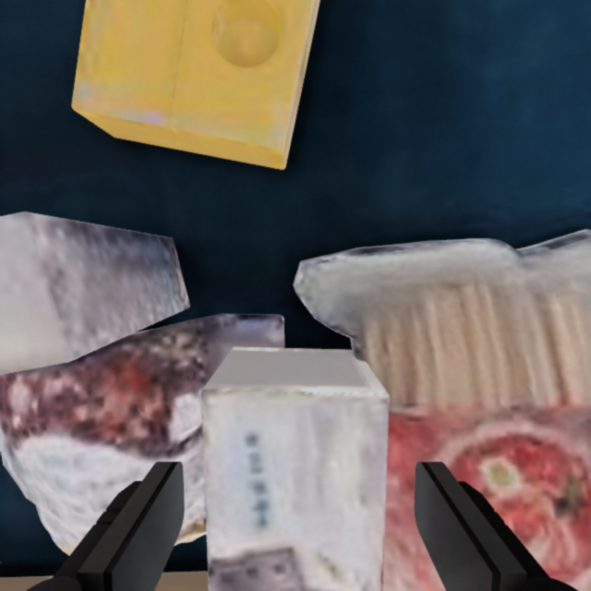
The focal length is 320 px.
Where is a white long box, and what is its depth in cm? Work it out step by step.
Location: (288, 433)
Edges: (204, 469), (386, 469)
Size in pixels = 386 - 204 = 182 px
Physical size ≈ 5.4 cm
Distance from the camera = focal length × physical size / size in pixels = 320 × 5.4 / 182 = 9.5 cm
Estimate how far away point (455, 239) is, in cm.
13.2
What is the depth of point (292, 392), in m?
0.09
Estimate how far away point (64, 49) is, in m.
0.12
